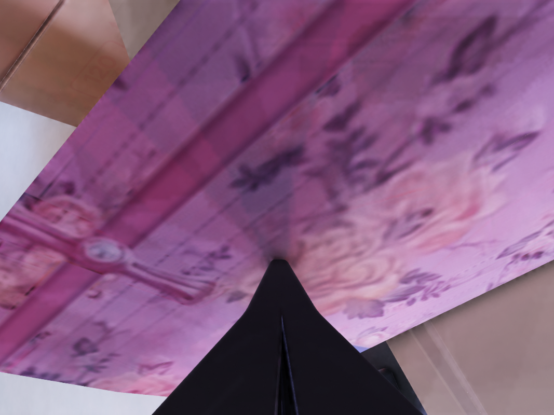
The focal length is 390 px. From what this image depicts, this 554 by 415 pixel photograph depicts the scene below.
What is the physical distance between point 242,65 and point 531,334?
0.511 feet

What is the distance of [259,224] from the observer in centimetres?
10.4

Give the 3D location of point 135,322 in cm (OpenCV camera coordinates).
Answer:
(-4.7, 3.8, 12.9)

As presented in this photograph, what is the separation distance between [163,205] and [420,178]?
6.4 centimetres

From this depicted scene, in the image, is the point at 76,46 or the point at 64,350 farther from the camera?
the point at 76,46

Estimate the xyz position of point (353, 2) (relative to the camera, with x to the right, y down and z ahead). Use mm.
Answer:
(13, -35, 67)

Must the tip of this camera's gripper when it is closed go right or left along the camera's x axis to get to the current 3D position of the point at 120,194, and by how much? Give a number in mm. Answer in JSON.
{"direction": "left", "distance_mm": 36}

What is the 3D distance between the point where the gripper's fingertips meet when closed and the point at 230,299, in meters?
0.021

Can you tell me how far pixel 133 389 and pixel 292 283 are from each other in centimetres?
11.5

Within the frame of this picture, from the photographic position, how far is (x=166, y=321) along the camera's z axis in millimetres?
132

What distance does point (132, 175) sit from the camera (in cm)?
8.5

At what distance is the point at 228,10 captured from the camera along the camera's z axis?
64 millimetres

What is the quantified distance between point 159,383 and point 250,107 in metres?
0.139

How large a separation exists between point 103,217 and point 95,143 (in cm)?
2.2

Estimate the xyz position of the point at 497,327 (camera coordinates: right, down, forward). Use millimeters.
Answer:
(91, 49, 163)

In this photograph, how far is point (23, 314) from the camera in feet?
0.382

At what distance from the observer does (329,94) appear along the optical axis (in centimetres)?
7.9

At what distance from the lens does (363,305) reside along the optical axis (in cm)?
15.0

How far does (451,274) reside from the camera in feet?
0.476

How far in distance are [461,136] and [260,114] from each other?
0.158 ft

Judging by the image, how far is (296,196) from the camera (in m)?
0.098

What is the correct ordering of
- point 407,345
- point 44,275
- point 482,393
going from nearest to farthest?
point 44,275 → point 482,393 → point 407,345

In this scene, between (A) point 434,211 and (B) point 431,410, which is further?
(B) point 431,410

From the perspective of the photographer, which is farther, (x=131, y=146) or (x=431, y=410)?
(x=431, y=410)

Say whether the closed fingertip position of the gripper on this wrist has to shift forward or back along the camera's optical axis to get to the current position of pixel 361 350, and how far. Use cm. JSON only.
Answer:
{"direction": "forward", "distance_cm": 7.0}

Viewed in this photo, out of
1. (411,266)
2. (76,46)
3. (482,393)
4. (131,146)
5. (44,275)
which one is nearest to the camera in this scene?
(131,146)

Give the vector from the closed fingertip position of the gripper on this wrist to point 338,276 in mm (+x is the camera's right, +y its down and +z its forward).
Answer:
(20, 2, 11)
